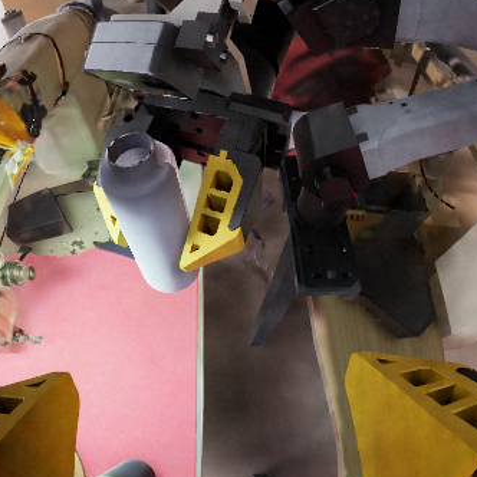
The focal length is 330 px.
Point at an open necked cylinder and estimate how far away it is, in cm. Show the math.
Location: (155, 221)
Edges: (117, 221), (186, 204)
Span in the image = sqrt((186 - 117)**2 + (221 - 204)**2) = 71 px
Physical span ~ 3.3 cm
Depth = focal length * physical span / span in the image = 330 * 3.3 / 71 = 15.3 cm
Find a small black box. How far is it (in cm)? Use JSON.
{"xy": [40, 220], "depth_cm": 38.1}
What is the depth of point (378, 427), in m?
0.070
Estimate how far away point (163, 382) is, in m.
0.319
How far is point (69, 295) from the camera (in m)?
0.367
